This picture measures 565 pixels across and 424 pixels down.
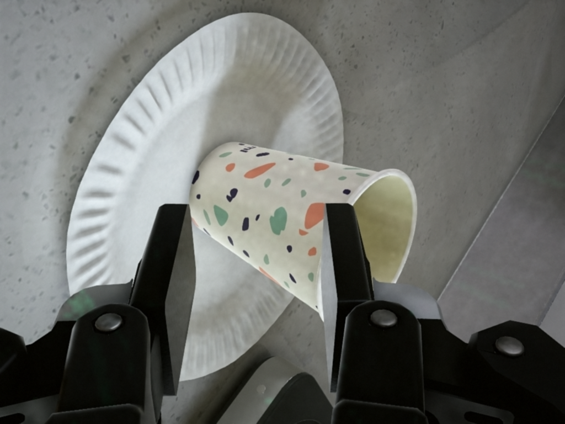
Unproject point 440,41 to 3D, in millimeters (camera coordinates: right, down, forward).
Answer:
(134, -145, 553)

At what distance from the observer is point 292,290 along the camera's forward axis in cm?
33.9

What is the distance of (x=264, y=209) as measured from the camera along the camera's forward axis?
337 mm

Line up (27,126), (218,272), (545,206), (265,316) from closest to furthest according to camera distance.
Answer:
(27,126) < (218,272) < (265,316) < (545,206)

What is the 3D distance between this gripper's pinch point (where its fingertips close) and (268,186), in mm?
195

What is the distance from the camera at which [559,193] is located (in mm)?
785

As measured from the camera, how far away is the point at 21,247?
30.6 centimetres

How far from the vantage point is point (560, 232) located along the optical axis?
0.756 meters

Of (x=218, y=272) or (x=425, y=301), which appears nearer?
(x=425, y=301)

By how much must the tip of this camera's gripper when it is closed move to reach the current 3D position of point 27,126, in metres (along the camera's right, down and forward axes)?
(-0.107, -0.044, 0.141)

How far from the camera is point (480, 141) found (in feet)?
2.283

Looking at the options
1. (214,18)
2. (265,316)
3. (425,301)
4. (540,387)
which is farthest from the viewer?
(265,316)

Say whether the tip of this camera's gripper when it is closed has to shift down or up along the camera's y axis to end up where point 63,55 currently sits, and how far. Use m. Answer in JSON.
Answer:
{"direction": "up", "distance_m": 0.076}

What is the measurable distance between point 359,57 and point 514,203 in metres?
0.413

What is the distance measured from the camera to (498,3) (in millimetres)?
617

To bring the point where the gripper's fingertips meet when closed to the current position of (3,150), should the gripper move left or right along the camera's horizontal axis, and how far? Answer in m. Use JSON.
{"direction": "left", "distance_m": 0.116}

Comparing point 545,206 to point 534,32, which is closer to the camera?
point 534,32

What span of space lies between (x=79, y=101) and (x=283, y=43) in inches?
5.26

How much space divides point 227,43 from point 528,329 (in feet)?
0.921

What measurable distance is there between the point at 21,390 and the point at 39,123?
0.218 meters

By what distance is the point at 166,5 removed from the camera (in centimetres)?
32.4

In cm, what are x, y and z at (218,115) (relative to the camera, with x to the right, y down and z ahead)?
(-3.7, -5.6, 37.6)

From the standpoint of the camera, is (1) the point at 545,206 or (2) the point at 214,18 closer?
(2) the point at 214,18

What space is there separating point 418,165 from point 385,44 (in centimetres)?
14.7

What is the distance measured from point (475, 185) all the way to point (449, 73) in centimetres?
18.2

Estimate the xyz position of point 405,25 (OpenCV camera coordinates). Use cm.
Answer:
(9.5, -14.4, 50.2)

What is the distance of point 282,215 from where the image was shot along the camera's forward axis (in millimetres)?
328
